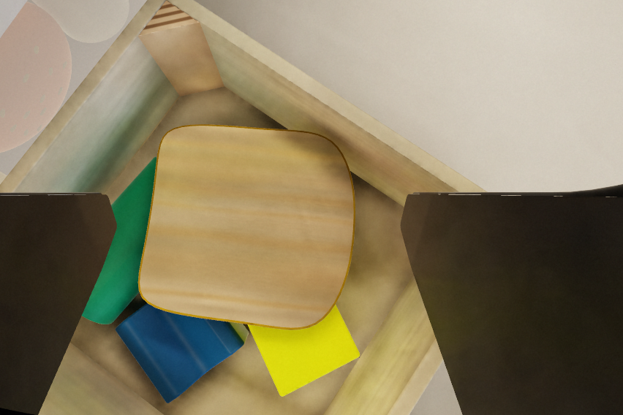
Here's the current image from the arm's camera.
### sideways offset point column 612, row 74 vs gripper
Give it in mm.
right 149mm

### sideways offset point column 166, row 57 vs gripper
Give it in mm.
left 34mm

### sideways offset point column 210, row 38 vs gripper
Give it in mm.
left 17mm

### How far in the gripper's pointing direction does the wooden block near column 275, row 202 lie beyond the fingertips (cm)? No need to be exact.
about 3cm

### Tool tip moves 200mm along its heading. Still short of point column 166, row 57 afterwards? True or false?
false

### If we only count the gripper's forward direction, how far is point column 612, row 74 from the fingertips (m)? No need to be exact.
about 0.10m

